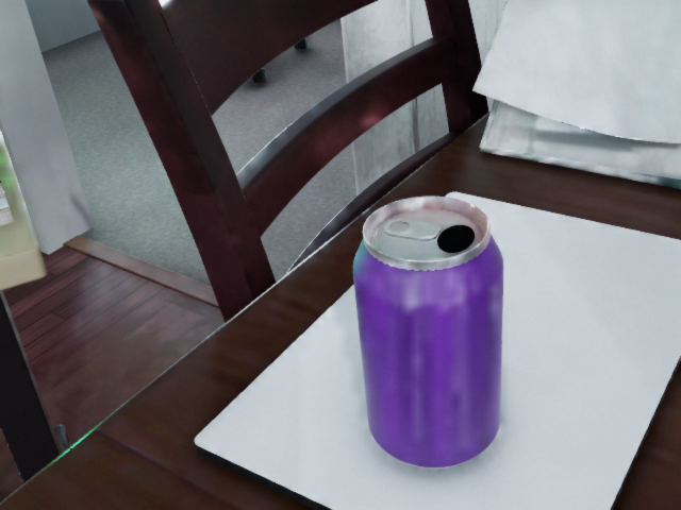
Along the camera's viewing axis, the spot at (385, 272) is 13 inches out.
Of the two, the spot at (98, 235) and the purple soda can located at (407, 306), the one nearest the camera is the purple soda can located at (407, 306).
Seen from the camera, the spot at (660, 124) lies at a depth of 24 inches.
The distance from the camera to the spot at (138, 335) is 70 inches.
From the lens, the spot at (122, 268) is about 79 inches away.
